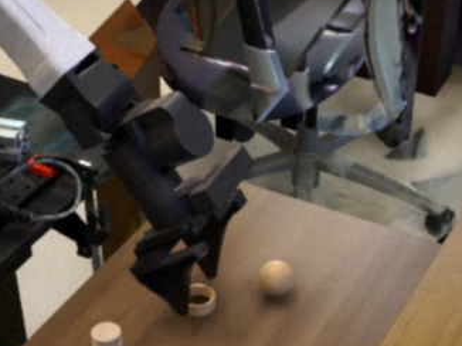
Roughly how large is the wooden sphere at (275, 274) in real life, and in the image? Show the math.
Actual size ~ 4.1 cm
Endpoints: (275, 261), (275, 296)
Size in pixels = 296 - 261 = 35 px
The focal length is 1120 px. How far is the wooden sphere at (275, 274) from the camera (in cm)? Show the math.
Depth = focal length * actual size / size in pixels = 1120 * 4.1 / 35 = 131.2 cm
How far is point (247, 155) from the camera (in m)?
1.20
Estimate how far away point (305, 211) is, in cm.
145.9
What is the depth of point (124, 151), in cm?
116.9
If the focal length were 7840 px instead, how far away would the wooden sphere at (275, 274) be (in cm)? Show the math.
Depth = focal length * actual size / size in pixels = 7840 * 4.1 / 35 = 918.4 cm
